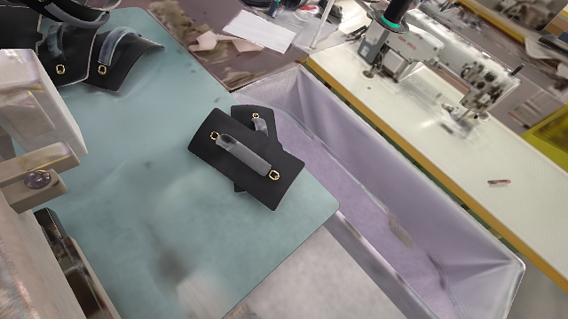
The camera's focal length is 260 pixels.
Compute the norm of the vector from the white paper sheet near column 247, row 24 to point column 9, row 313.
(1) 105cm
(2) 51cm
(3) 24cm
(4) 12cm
(1)
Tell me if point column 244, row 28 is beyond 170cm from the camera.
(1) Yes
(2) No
(2)
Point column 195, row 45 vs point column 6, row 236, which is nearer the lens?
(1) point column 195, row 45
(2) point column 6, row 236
(2)
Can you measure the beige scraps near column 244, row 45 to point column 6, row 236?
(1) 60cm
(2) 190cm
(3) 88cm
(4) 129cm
(3)
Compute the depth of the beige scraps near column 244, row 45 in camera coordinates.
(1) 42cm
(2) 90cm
(2)
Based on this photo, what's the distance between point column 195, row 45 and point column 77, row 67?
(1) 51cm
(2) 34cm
(2)
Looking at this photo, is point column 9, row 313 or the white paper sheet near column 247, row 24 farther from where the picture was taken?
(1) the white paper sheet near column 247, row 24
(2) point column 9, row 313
(1)
